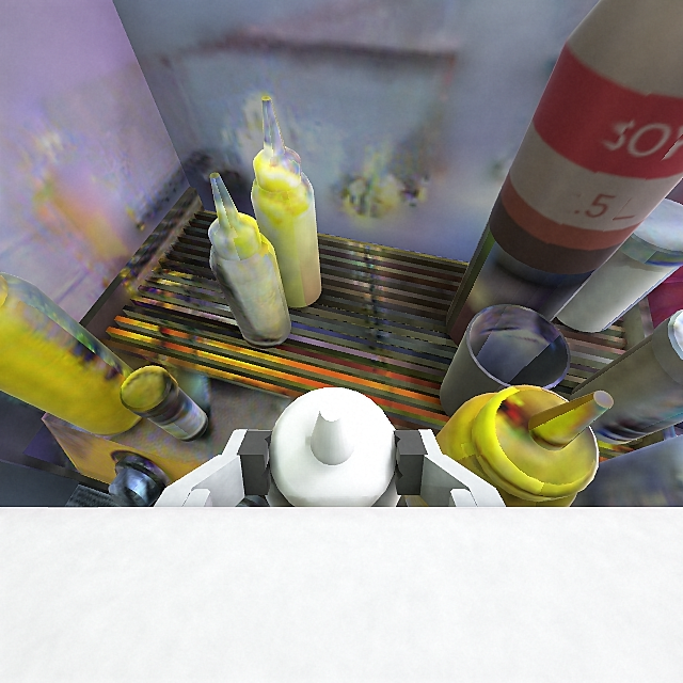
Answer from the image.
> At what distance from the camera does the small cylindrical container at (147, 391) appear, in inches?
9.8
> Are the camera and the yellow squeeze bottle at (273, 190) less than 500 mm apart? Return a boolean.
True
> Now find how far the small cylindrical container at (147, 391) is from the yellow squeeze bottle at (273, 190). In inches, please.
6.9
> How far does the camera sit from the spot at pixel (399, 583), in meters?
0.068
